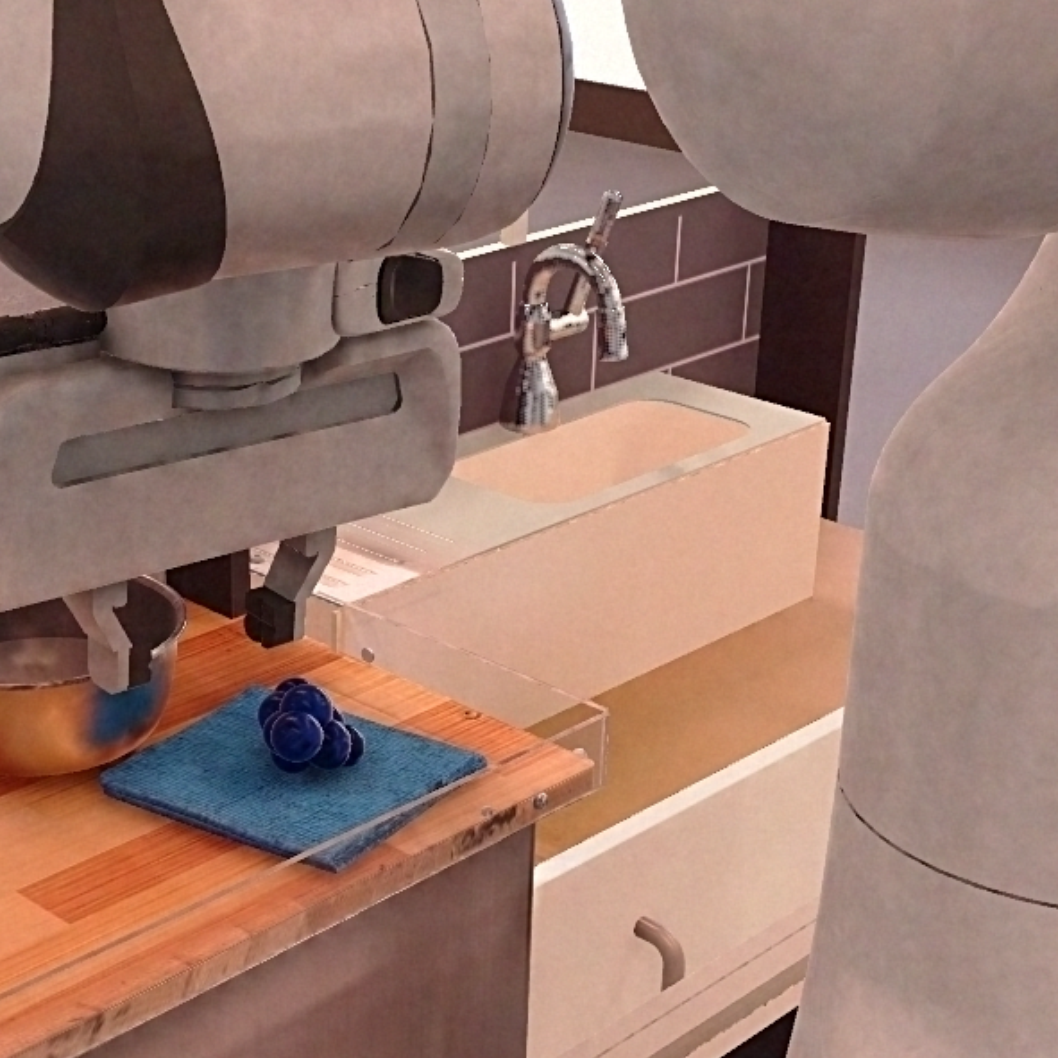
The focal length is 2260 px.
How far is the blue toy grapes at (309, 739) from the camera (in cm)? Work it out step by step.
Real size ~ 3.8 cm
Edge pixels: (270, 693), (335, 769)
Apparent size = sqrt((335 - 270)**2 + (769 - 693)**2) = 100 px
Depth = focal length * real size / apparent size = 2260 * 3.8 / 100 = 85.9 cm
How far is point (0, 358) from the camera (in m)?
0.696
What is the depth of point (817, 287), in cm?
125.6
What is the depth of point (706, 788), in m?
1.006
